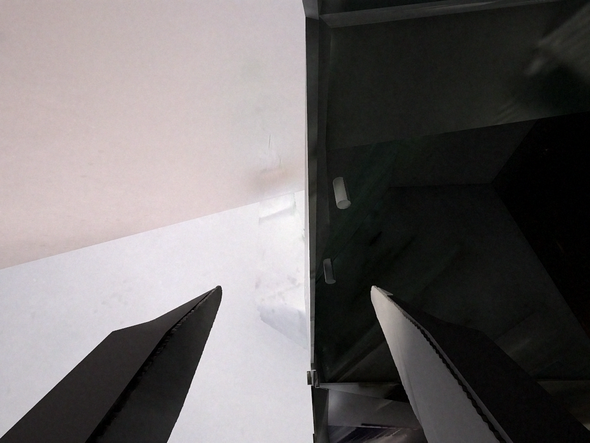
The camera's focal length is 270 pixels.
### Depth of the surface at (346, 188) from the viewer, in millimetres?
Approximately 117 mm.

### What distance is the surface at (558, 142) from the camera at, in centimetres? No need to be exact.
About 42 cm from the camera.

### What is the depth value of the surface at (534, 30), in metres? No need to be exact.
0.16 m from the camera.

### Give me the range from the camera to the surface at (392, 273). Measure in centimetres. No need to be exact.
Its depth is about 49 cm.

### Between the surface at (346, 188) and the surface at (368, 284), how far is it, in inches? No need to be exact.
Roughly 16 in.

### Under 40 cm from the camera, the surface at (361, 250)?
no

